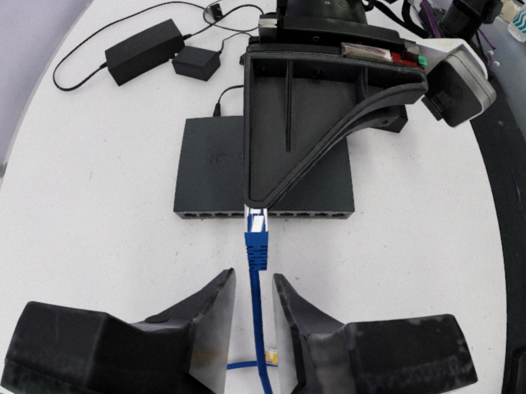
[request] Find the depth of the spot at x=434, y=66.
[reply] 12.5 centimeters
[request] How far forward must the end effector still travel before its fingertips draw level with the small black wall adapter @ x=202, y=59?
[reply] 25.0 centimeters
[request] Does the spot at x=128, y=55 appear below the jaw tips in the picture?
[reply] No
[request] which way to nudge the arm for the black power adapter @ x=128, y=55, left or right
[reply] Left
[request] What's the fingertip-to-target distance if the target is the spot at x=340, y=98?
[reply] 10.5 centimeters
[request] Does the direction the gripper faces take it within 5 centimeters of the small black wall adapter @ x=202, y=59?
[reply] No
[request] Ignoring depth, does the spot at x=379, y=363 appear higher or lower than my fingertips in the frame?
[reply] Lower
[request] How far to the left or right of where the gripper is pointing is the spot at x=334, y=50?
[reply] Right: 4.3 centimeters
